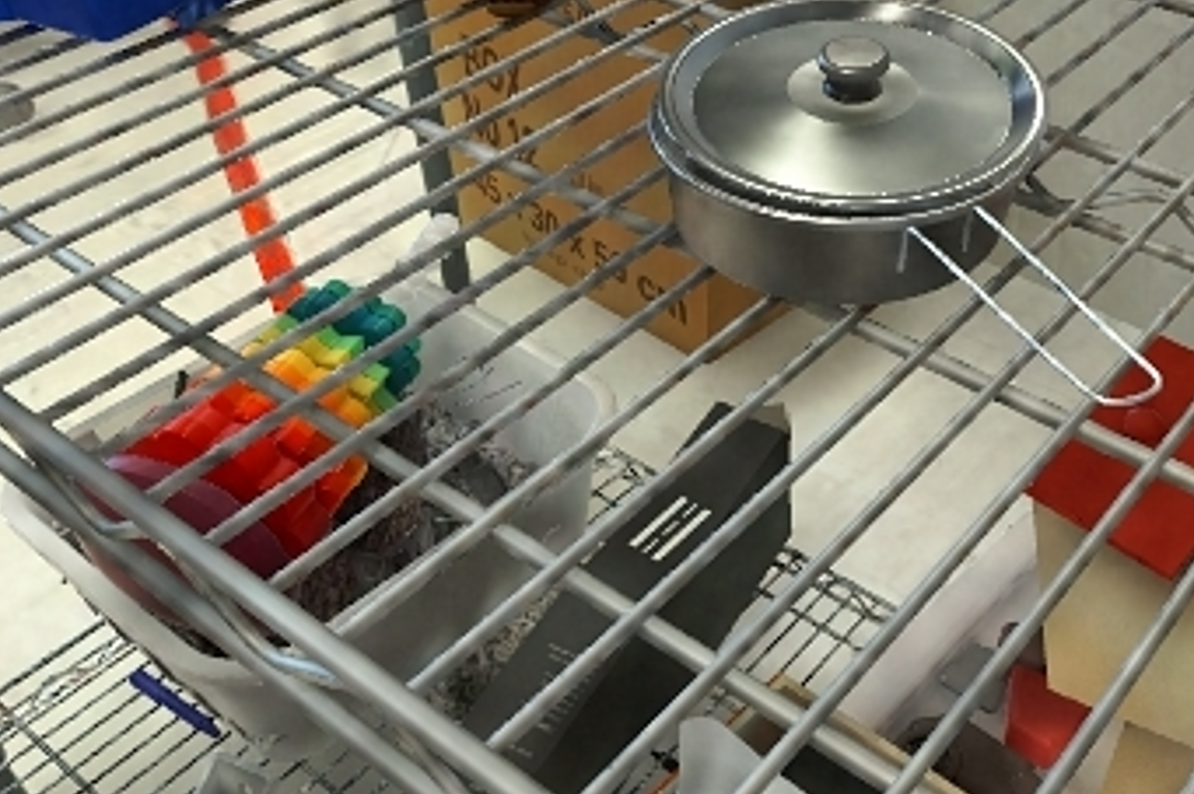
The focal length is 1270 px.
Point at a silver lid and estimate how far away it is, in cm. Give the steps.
Position in the image: (726, 99)
Endpoints: (655, 103), (1049, 103)
Size in pixels = 1049 − 655 = 394 px
Real size ≈ 9.9 cm
Distance = focal length × real size ÷ size in pixels = 1270 × 9.9 ÷ 394 = 31.9 cm
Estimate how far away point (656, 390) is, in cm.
28.7
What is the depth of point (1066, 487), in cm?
58.4
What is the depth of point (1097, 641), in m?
0.594
